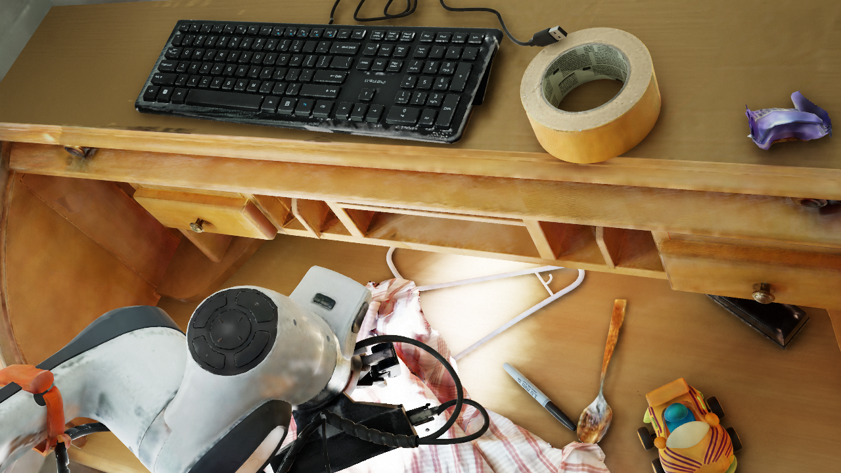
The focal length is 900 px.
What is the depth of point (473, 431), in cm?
116.6
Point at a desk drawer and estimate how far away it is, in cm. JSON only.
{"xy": [738, 280], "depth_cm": 93.3}
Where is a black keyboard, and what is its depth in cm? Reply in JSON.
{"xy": [237, 81], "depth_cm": 102.3}
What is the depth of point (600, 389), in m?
1.126
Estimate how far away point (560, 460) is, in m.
1.089
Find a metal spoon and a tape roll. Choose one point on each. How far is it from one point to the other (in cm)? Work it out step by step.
Metal spoon: at (587, 429), depth ≈ 110.9 cm
Tape roll: at (537, 96), depth ≈ 80.2 cm
Offset in the image plane ≈ 37.6 cm
Depth offset = 110.9 - 80.2 = 30.7 cm
Total distance = √(offset in the image plane² + depth offset²) = √(37.6² + 30.7²) = 48.5 cm
